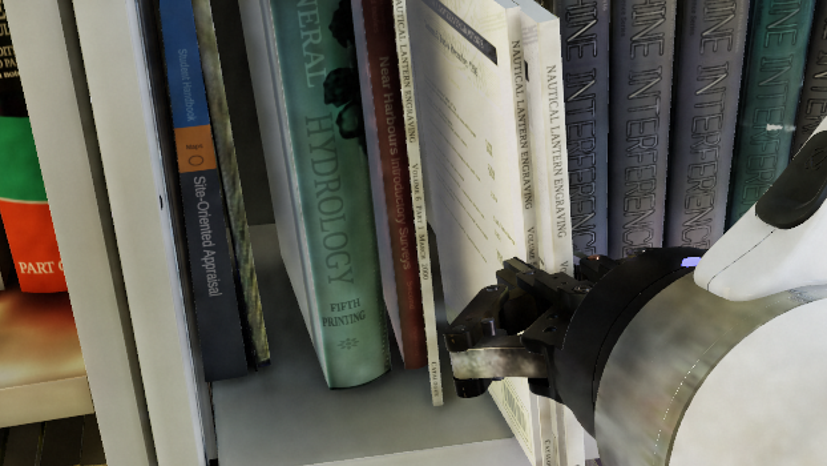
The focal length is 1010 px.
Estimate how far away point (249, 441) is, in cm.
55.8
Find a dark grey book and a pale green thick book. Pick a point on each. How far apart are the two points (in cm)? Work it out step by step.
Dark grey book: at (217, 317), depth ≈ 58.6 cm
Pale green thick book: at (321, 225), depth ≈ 53.9 cm
Gap across the image ≈ 7.9 cm
Depth gap = 58.6 - 53.9 = 4.7 cm
Straight-line distance = √(gap across the image² + depth gap²) = √(7.9² + 4.7²) = 9.2 cm
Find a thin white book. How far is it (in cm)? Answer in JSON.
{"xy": [549, 53], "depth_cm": 37.7}
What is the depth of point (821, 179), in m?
0.261
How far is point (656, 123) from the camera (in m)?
0.626
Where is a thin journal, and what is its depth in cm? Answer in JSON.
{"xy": [435, 381], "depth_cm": 57.3}
